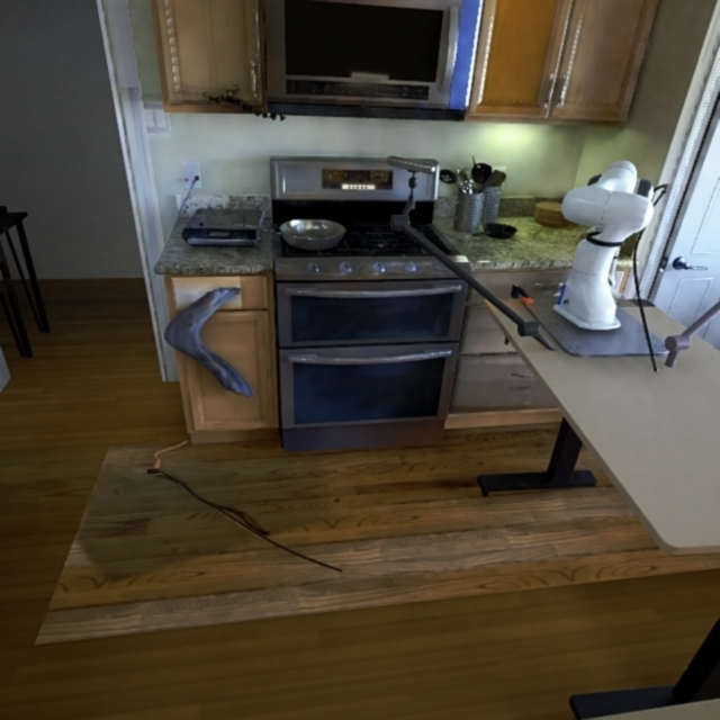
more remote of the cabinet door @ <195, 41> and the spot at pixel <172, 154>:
the spot at pixel <172, 154>
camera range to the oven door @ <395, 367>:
228 centimetres
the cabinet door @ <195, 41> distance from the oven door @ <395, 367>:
143 centimetres
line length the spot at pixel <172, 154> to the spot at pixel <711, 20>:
213 centimetres
